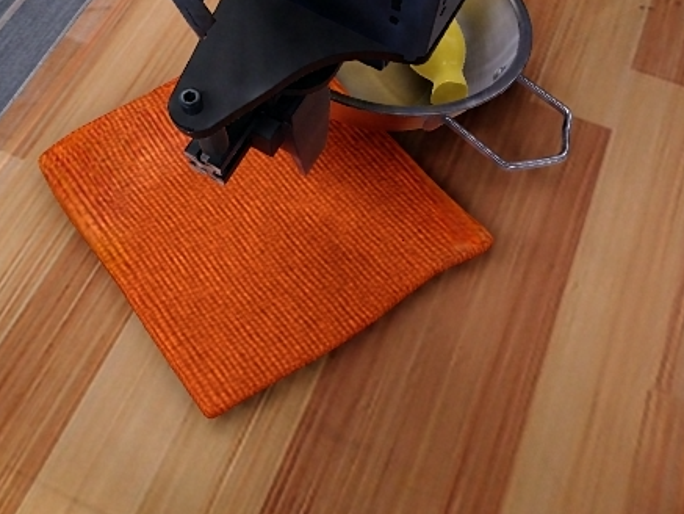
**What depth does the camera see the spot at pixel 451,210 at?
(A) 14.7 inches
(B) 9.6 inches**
B

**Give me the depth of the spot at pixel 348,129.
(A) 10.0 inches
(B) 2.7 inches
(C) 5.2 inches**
A

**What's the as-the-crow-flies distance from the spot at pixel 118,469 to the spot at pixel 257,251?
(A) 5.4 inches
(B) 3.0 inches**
B

